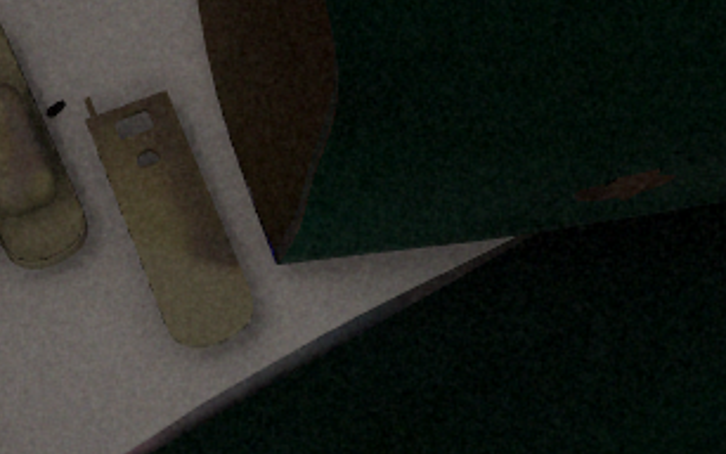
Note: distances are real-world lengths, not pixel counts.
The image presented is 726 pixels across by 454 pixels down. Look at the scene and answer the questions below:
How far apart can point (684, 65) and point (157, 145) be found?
0.743 feet

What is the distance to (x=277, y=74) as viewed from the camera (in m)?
0.519

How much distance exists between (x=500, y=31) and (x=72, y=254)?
0.803ft

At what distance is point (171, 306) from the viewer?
1.557 feet

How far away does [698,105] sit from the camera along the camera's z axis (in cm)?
35.3

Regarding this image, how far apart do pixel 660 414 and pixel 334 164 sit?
0.206 meters

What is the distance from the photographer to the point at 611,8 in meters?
0.293

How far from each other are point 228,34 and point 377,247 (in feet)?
0.363

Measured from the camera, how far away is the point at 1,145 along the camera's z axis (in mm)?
481

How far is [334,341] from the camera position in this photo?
497 millimetres

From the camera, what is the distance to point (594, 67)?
1.048 ft

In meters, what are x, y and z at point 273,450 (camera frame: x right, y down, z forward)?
(-0.033, 0.082, 0.485)

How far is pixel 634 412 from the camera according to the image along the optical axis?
503 mm

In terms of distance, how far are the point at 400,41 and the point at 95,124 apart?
23.7cm

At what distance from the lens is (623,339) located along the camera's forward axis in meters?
0.511

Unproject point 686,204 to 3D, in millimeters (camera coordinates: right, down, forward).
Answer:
(122, -9, 513)

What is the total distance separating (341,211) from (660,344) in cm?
16.3

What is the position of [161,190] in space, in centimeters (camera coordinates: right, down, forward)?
(-7.5, -1.4, 48.8)
